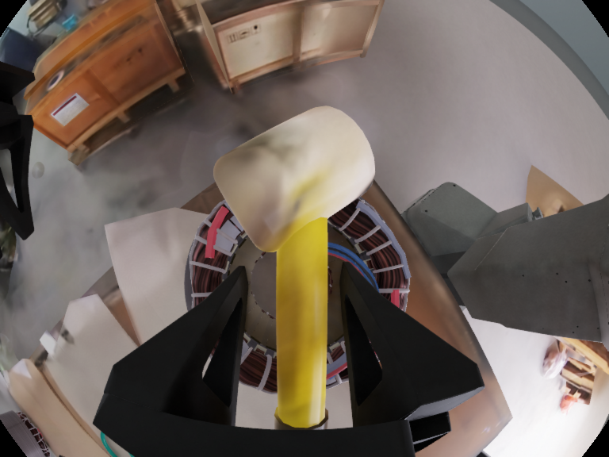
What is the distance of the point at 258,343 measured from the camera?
5.50 inches

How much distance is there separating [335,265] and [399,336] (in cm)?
16.8

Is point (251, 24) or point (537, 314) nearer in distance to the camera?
point (537, 314)

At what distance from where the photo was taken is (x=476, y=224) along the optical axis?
694mm

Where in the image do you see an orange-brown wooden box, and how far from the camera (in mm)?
[70,105], 752 mm

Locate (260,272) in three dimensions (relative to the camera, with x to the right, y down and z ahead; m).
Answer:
(-0.050, 0.050, 0.278)

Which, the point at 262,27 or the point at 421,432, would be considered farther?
the point at 262,27

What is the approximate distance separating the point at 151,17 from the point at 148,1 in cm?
20.7

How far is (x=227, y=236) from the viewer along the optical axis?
12.6 centimetres

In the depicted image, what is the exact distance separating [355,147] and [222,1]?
1333 mm

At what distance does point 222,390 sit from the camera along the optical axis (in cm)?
8.2

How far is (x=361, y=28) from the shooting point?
3.437 ft

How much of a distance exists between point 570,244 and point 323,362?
0.403 meters

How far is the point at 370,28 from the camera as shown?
1.038 meters

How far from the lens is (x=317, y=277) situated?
9.8 cm

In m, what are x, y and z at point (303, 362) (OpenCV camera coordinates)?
(0.000, 0.055, 0.093)

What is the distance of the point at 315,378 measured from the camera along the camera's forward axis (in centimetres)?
9.4

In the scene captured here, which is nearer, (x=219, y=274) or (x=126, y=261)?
(x=219, y=274)
